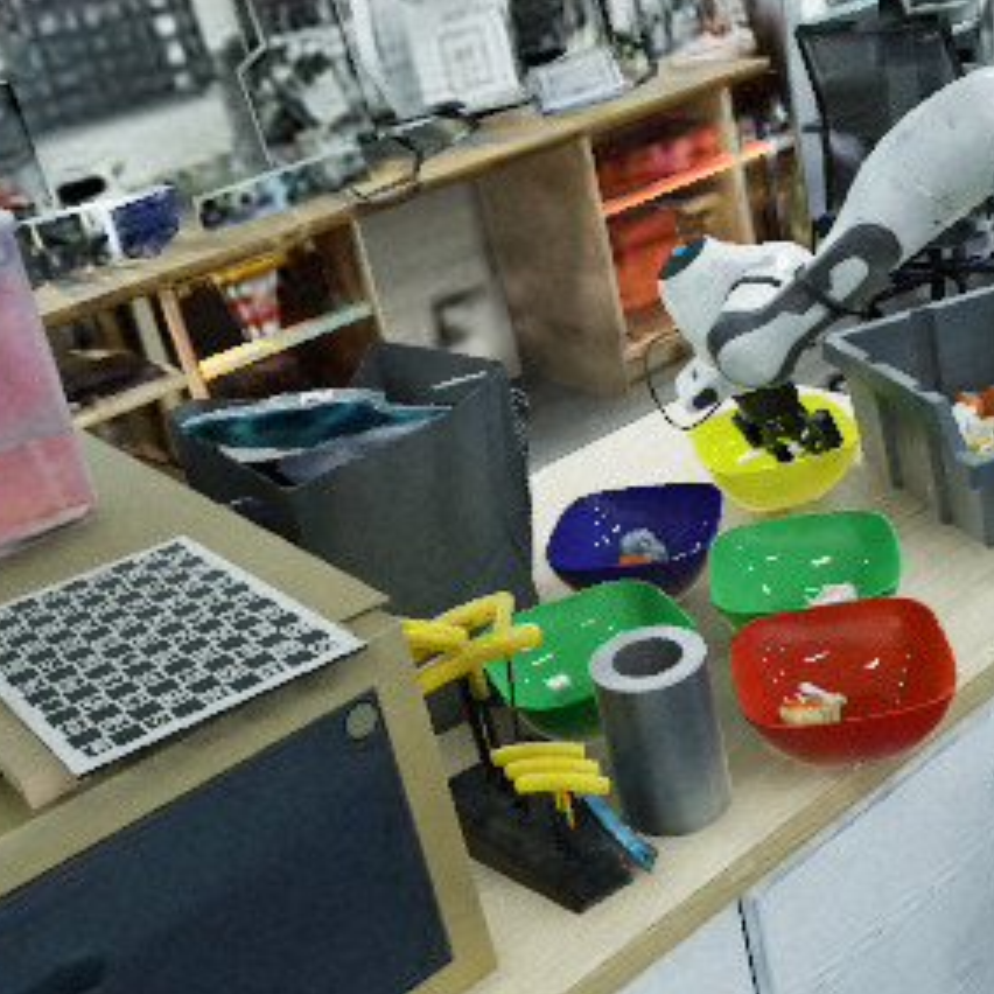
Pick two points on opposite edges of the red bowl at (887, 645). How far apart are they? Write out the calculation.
Actual span ≈ 19.9 cm
Edges: (739, 704), (955, 661)
Apparent span = √((955 − 739)² + (704 − 661)²) = 220 px
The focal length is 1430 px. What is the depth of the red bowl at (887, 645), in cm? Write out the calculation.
Distance from the camera = focal length × actual span ÷ apparent span = 1430 × 19.9 ÷ 220 = 129.3 cm
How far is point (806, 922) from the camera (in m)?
1.281
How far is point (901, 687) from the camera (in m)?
1.363
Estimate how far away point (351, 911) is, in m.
1.032
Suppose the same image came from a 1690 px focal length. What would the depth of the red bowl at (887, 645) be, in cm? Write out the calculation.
Distance from the camera = focal length × actual span ÷ apparent span = 1690 × 19.9 ÷ 220 = 152.9 cm
